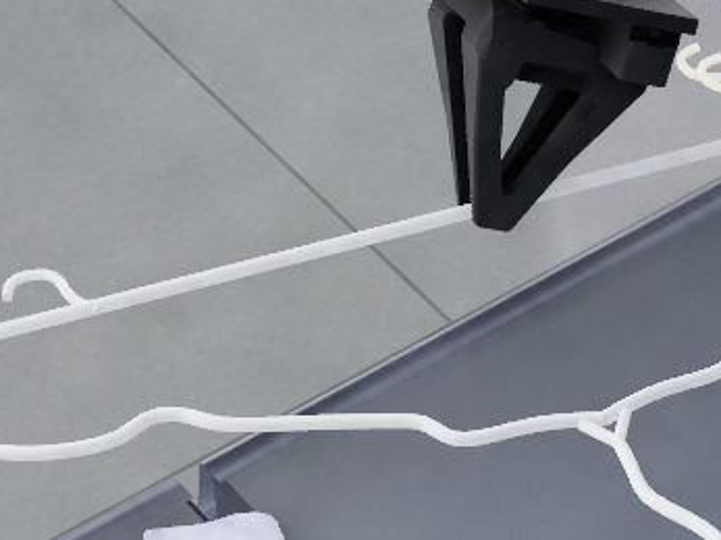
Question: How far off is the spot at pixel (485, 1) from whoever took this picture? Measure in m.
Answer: 1.36

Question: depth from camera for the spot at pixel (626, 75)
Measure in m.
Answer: 1.35

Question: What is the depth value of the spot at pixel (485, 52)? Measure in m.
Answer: 1.35

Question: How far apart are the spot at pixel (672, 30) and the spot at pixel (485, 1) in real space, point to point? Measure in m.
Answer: 0.07

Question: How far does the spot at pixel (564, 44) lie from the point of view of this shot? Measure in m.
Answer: 1.36

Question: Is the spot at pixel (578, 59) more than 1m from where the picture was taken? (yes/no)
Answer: Yes

